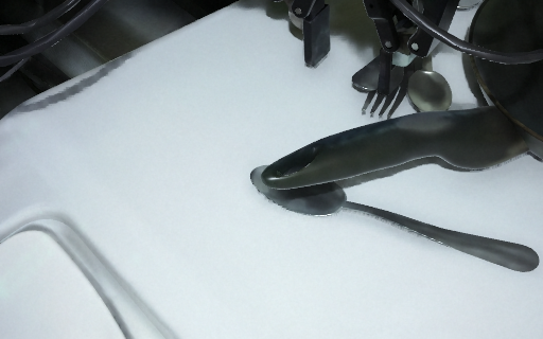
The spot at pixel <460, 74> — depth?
Roughly 807 millimeters

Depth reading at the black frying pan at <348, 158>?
Roughly 665 millimeters

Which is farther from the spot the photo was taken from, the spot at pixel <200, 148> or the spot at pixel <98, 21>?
The spot at pixel <98, 21>

